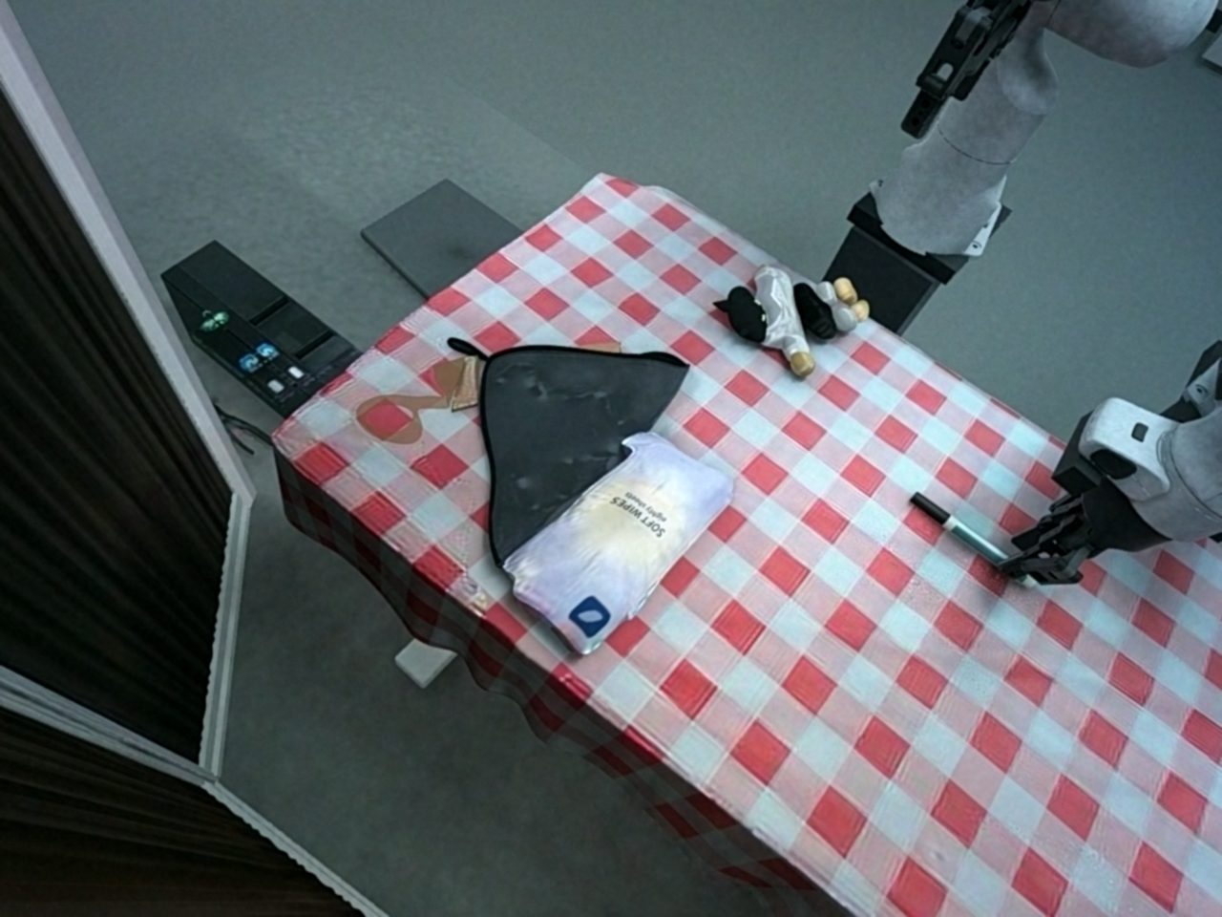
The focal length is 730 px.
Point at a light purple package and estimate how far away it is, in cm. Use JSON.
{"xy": [607, 534], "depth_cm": 65.1}
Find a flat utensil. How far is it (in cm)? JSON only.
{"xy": [470, 375], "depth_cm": 78.6}
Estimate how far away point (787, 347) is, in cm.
87.0
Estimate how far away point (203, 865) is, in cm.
56.3
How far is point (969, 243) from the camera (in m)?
1.003
